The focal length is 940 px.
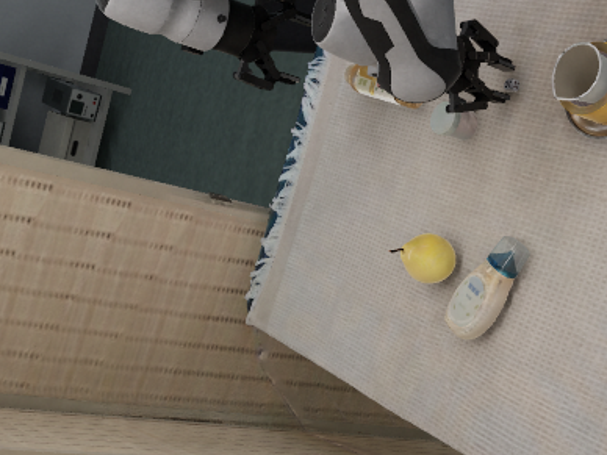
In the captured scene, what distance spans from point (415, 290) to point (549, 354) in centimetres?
28.0

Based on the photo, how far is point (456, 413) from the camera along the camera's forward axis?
139.9 centimetres

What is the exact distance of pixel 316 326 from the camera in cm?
169.5

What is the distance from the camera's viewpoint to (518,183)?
1.385 meters

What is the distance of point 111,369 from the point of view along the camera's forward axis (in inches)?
73.37

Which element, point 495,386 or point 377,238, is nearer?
point 495,386

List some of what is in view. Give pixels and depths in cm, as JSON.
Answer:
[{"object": "yellow pear", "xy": [423, 255], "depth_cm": 141.3}, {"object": "squeeze bottle", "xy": [485, 302], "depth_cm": 134.3}, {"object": "white cup", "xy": [578, 77], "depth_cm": 127.7}]

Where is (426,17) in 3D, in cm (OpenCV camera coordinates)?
(14.3, -24.6, 112.7)

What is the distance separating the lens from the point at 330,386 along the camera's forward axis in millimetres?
2189

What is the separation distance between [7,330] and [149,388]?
0.345 metres

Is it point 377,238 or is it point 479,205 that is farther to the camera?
point 377,238

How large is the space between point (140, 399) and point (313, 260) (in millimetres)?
499

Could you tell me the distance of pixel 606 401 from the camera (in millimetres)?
1208

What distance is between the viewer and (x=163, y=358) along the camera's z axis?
1.919m

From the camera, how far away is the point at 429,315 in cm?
147.8

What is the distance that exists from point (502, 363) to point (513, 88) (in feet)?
1.313

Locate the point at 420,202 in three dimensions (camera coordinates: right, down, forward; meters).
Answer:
(0.187, -0.040, 1.540)

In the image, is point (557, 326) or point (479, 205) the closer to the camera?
point (557, 326)
